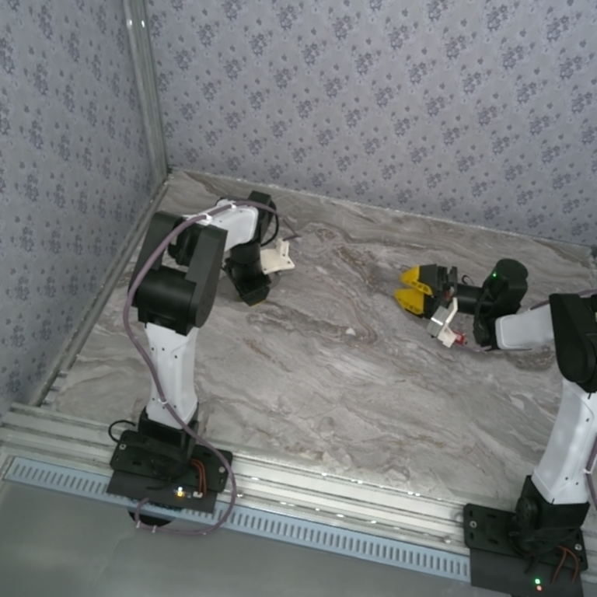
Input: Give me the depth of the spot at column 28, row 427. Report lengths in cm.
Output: It's roughly 86.1 centimetres from the lens.
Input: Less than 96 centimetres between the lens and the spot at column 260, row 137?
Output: No
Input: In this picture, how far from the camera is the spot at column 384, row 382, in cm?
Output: Roughly 97.9 centimetres.
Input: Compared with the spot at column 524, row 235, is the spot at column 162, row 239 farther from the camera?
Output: No
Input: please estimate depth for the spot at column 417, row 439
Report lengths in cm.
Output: 91.1 centimetres.
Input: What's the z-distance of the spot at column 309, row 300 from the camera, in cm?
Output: Roughly 108.7 centimetres.
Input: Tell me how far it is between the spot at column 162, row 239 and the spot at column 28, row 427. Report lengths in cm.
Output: Approximately 51.4 centimetres.
